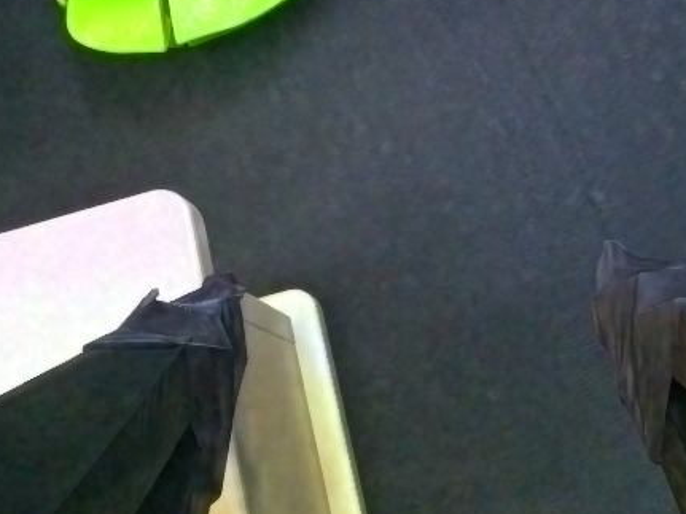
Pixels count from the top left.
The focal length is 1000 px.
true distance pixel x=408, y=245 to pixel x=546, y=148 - 4.8 cm.
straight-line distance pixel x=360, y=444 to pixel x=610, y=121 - 11.4 cm.
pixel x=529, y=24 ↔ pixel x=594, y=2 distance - 2.0 cm.
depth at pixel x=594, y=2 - 28.8 cm.
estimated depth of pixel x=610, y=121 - 28.0 cm.
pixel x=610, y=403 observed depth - 26.6 cm.
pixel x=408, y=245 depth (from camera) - 28.5 cm.
